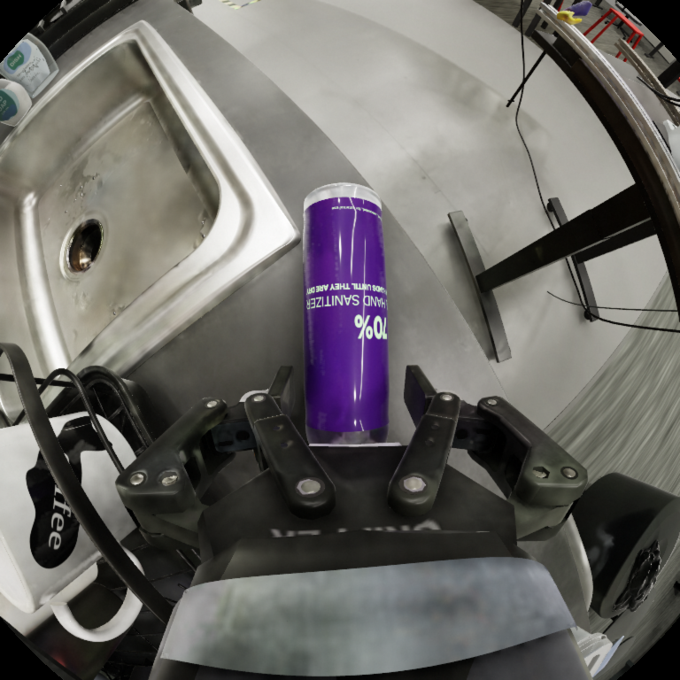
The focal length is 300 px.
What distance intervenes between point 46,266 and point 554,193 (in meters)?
1.825

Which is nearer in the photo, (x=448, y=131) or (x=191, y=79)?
(x=191, y=79)

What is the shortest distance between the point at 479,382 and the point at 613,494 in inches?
59.80

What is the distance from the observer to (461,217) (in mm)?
1009

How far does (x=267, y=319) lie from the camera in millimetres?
193

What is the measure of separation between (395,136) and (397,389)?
1.305 metres

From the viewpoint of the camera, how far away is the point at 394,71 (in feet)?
3.671

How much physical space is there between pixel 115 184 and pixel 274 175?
13.62 inches

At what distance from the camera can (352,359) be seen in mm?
145

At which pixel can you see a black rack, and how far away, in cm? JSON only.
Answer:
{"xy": [122, 563], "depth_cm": 6.7}

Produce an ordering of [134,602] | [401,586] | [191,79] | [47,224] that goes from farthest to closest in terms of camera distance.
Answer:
[47,224] → [191,79] → [134,602] → [401,586]

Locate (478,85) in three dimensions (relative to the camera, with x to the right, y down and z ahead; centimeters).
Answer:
(76.6, -140.7, 112.4)

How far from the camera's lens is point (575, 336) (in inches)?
42.04

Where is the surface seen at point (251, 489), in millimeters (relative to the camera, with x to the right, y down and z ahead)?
(-24, 40, 71)

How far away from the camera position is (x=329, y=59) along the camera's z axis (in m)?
1.120

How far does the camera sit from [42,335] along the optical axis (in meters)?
0.299

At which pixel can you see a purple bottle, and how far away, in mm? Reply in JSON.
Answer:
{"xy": [357, 378], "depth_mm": 145}

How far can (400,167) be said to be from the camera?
1.090 meters

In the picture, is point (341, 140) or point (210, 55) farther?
point (341, 140)
